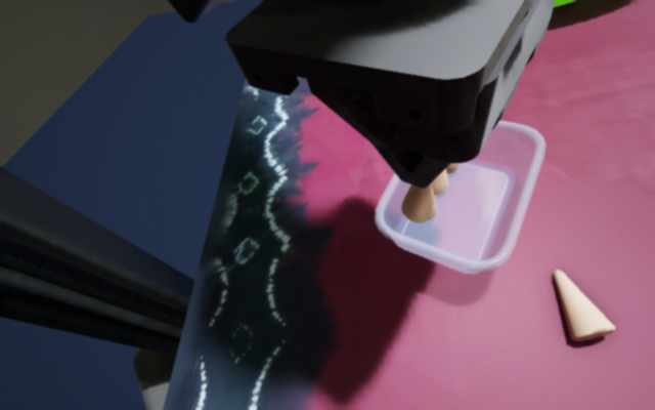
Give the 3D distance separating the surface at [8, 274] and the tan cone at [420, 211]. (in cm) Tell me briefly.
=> Around 40.5 cm.
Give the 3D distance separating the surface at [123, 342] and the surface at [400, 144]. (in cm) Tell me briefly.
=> Around 55.0 cm.
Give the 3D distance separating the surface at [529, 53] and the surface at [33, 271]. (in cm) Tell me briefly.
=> Around 46.7 cm.
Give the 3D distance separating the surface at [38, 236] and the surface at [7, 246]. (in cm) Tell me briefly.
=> Around 2.7 cm.
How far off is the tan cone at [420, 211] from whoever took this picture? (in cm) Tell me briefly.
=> 17.2 cm.
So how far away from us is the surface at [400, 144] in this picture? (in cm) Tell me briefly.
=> Roughly 8.0 cm from the viewpoint.
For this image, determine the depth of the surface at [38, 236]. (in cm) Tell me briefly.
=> 31.8 cm or so.
